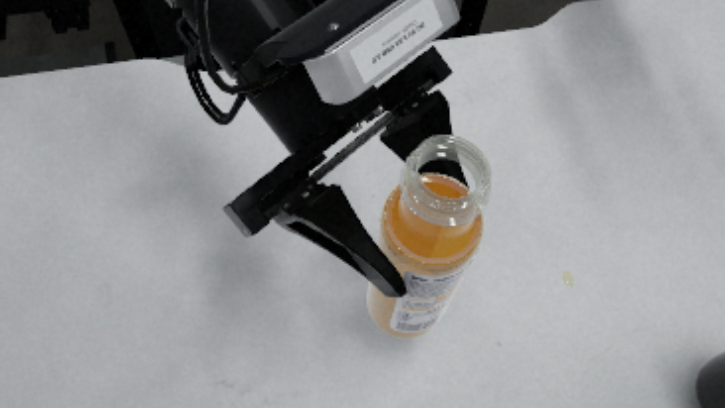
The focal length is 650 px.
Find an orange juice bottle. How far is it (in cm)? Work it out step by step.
Pixel: (458, 179)
Endpoints: (380, 213), (473, 259)
Apparent size = sqrt((473 - 380)**2 + (259 - 213)**2) = 104 px
Real size ~ 5.2 cm
Distance = focal length * real size / apparent size = 650 * 5.2 / 104 = 32.5 cm
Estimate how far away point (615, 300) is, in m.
0.507
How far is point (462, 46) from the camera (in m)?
0.615
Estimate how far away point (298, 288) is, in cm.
48.8
